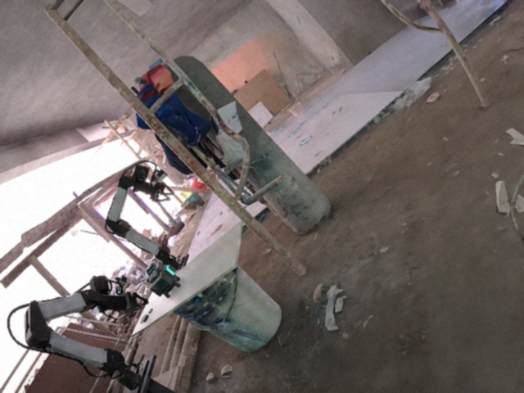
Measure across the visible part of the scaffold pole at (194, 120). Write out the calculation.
Physical size: about 21.9 cm
Endpoints: (168, 145), (212, 104)
Size in the image = sqrt((212 - 168)^2 + (145 - 104)^2) = 60 px
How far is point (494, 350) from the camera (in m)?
0.363
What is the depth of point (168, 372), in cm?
104.9
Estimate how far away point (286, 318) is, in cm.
98.3
